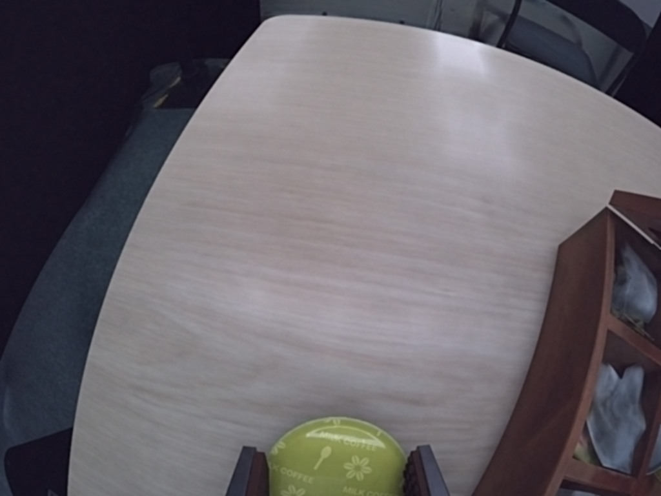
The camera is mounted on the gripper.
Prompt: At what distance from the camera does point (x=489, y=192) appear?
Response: 18.0 cm

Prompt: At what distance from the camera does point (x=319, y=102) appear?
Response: 21.3 cm

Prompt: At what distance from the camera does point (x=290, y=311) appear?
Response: 14.8 cm

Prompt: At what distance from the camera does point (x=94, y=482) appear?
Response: 10.1 cm

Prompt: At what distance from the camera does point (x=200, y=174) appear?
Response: 18.5 cm

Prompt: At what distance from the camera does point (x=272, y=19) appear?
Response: 28.5 cm

